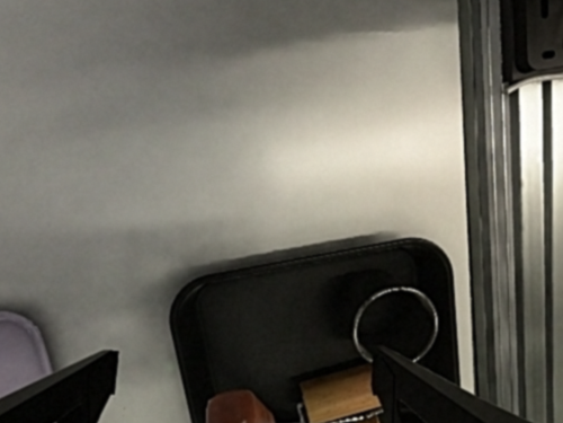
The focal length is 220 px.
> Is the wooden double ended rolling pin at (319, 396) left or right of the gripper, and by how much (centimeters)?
right 6.1 cm
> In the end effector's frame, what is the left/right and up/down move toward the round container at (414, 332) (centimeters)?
right 14.5 cm, down 6.5 cm
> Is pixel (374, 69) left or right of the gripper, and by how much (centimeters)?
right 10.8 cm
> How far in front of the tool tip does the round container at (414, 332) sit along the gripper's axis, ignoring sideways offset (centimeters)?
10.9 cm
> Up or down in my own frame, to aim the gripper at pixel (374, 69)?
up
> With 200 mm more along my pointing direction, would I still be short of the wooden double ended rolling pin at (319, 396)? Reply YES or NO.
NO
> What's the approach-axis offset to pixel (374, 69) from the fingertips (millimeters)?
117 mm
